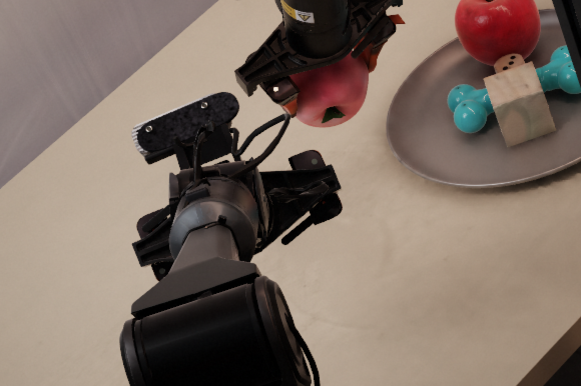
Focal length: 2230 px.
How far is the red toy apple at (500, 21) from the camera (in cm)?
209.9
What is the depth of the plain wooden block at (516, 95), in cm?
207.5
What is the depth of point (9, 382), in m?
2.014
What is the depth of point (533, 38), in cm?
210.9
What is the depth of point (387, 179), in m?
2.064
